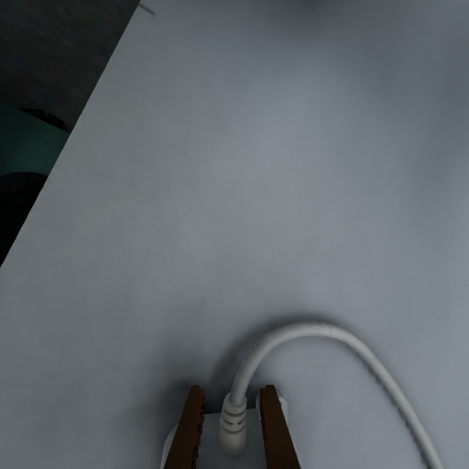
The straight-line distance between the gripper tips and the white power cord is 12.9 centimeters.
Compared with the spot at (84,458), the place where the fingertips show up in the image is higher.
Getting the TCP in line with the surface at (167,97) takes 3.5 centimeters to the left and 15.2 centimeters up.
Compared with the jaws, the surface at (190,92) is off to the left.
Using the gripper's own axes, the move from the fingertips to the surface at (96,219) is 6.9 centimeters to the left, 8.8 centimeters up and 1.4 centimeters forward.
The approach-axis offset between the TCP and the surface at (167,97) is 2.7 centimeters.
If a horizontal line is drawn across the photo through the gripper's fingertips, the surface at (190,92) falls above it.
